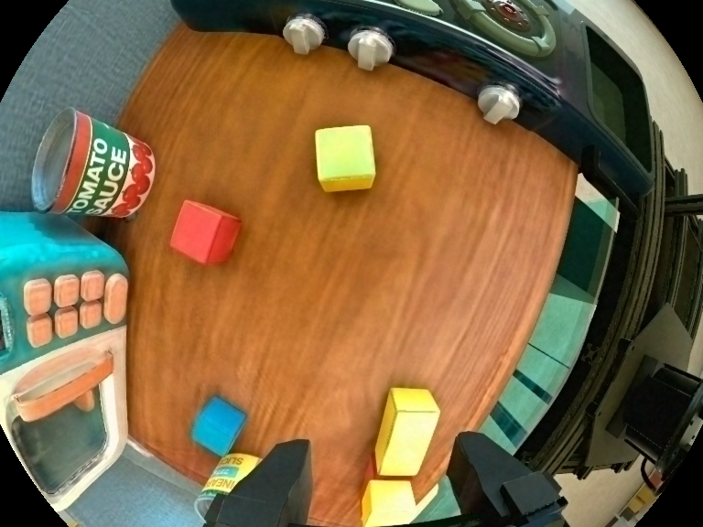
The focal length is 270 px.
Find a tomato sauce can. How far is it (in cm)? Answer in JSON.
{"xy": [91, 170], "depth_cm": 9.5}
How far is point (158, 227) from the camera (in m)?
0.16
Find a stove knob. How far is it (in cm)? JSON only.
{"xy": [294, 31], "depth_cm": 12.2}
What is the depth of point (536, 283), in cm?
16.1
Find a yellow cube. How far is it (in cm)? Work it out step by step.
Location: (346, 154)
Edge pixels: (316, 161), (373, 156)
Size in the image = sqrt((373 - 316)**2 + (161 - 156)**2) = 57 px
Real size ~ 2.9 cm
Distance from the camera = focal length * real size / size in the image = 270 * 2.9 / 57 = 13.7 cm
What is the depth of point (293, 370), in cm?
16.5
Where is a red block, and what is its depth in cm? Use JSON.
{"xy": [210, 243], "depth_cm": 13.0}
